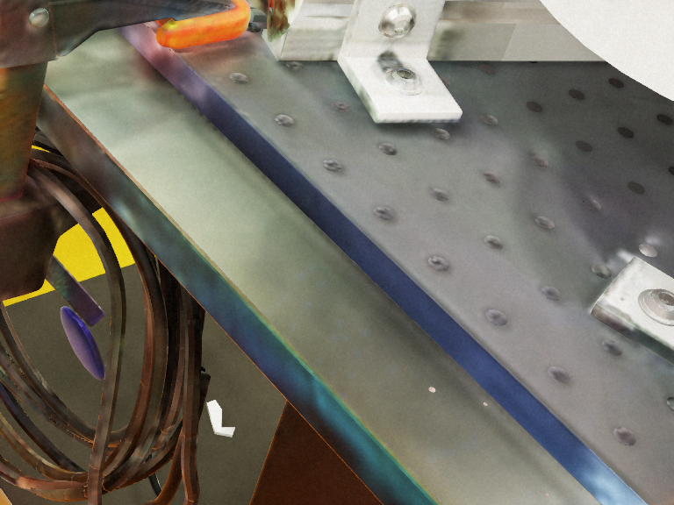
The dark curved cable seen at (111, 268) is at a depth of 0.448 meters.
Pixel (325, 345) and the dark curved cable seen at (111, 268) sit about 0.115 meters from each other.
Pixel (258, 51) has a depth from the camera of 0.453 meters.
In terms of distance to the camera, between pixel (325, 345) and pixel (319, 455) the larger belongs to pixel (319, 455).
Pixel (180, 161) has a depth from the camera of 0.412 meters.
Pixel (369, 246) sits 0.389 meters from the camera.
Seen from the camera, pixel (232, 275) lies at a depth of 0.377 meters.
Measured from the camera, pixel (534, 289) is 0.390 meters away.
